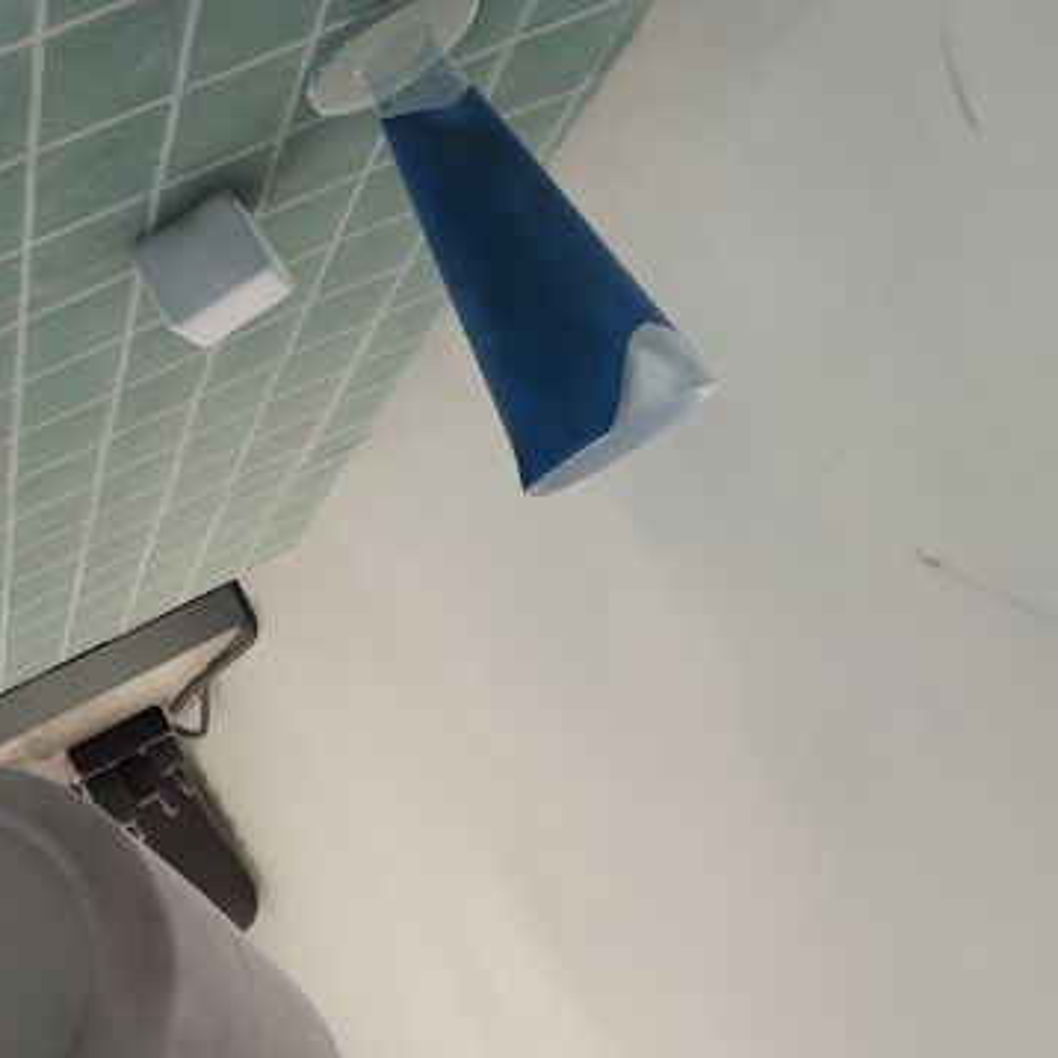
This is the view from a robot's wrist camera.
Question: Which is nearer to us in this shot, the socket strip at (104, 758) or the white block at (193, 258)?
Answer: white block

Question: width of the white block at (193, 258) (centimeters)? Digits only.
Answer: 3.7

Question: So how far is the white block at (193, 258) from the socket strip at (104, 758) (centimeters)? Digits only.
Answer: 83.8

